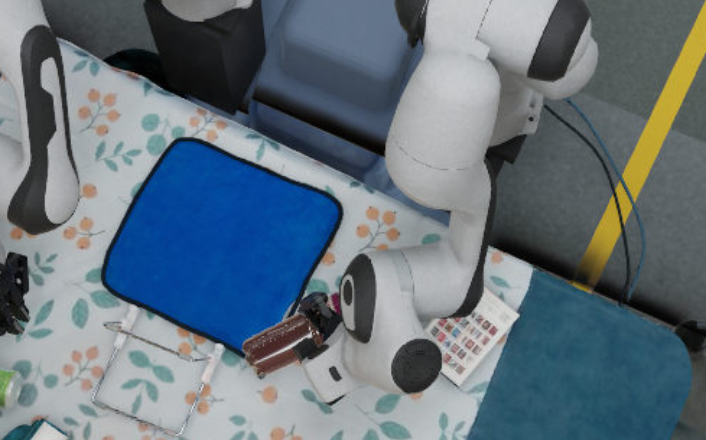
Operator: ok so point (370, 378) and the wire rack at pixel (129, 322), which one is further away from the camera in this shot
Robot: wire rack at pixel (129, 322)
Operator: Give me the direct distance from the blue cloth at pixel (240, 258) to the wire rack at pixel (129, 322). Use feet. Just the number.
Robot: 0.6
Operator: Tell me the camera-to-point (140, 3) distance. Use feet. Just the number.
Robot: 9.6
